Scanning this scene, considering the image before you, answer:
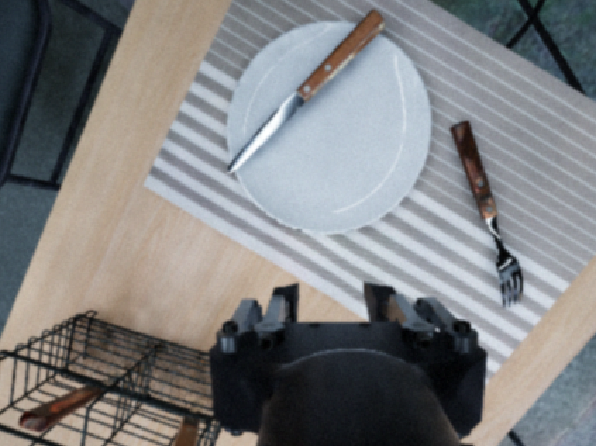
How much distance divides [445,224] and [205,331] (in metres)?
0.303

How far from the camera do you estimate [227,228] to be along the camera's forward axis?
0.399m

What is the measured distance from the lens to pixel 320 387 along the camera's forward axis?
0.074 metres

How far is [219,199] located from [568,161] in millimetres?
359

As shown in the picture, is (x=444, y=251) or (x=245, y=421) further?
(x=444, y=251)

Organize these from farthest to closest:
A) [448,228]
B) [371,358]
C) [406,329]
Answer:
[448,228], [406,329], [371,358]

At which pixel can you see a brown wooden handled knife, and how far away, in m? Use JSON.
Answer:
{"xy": [340, 54], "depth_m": 0.343}

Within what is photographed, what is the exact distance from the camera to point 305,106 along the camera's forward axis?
0.374 m

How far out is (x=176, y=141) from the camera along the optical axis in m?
0.394

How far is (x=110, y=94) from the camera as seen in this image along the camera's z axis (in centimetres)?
39.8

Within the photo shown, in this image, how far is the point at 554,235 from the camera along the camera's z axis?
1.207 ft

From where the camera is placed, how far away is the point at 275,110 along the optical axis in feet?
1.235

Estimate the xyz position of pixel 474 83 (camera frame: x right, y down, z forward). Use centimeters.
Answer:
(17.1, -13.3, 36.1)

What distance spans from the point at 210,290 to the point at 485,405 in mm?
349

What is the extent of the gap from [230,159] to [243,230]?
78mm

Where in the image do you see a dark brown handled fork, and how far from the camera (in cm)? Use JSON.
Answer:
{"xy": [468, 152], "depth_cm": 35.6}

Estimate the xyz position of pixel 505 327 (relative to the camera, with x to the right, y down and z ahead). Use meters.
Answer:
(0.227, 0.116, 0.382)

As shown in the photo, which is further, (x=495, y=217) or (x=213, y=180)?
(x=213, y=180)

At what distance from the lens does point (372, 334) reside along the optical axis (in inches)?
5.02
